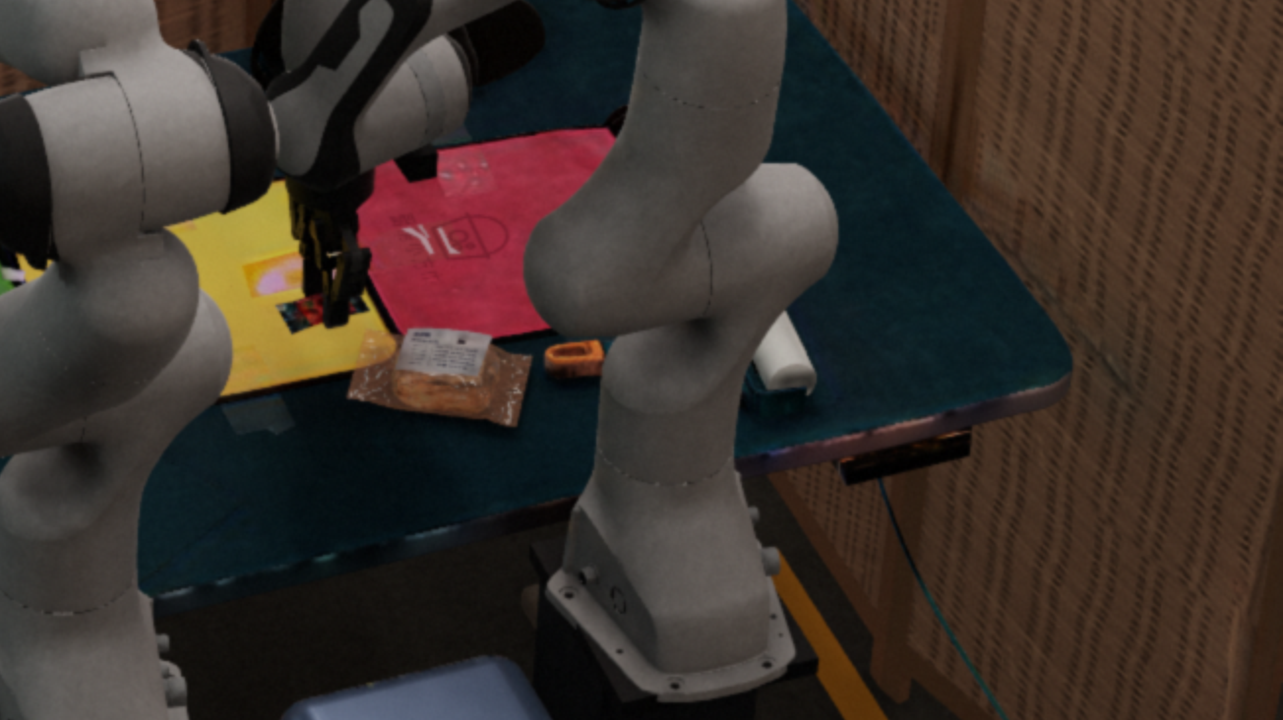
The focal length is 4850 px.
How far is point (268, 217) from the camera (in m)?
4.35
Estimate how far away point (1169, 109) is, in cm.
430.1
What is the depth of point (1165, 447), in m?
4.46
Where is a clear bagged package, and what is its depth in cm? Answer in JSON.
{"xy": [398, 378], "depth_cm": 412.2}
